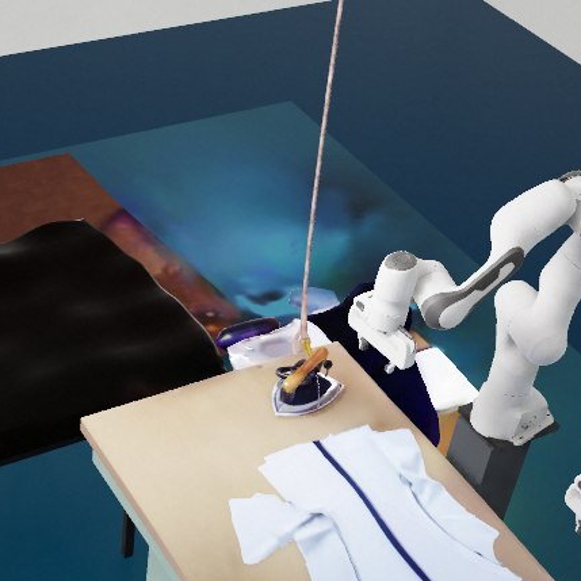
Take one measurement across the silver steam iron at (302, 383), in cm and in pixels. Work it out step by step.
Real span ≈ 13.6 cm
Edge pixels: (293, 365), (316, 411)
Apparent span = sqrt((316 - 293)^2 + (411 - 365)^2) = 51 px
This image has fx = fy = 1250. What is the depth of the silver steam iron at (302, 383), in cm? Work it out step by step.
Depth = focal length * real span / apparent span = 1250 * 13.6 / 51 = 333.3 cm
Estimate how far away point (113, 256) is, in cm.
378.6
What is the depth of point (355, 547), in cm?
289.7
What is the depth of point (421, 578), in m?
2.84
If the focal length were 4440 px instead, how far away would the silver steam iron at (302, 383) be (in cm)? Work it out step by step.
Depth = focal length * real span / apparent span = 4440 * 13.6 / 51 = 1184.0 cm
